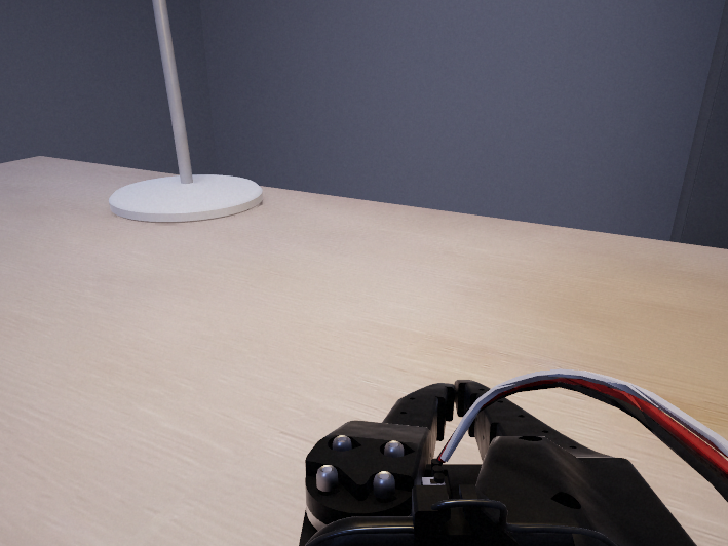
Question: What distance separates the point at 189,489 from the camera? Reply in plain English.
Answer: The range from the camera to the point at 189,489 is 21.5 cm.

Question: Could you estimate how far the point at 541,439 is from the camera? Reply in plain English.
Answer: The camera sees the point at 541,439 at a depth of 10.5 cm.

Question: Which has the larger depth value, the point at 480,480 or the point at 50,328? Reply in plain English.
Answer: Depth comparison of the point at 480,480 and the point at 50,328: the farther is the point at 50,328.

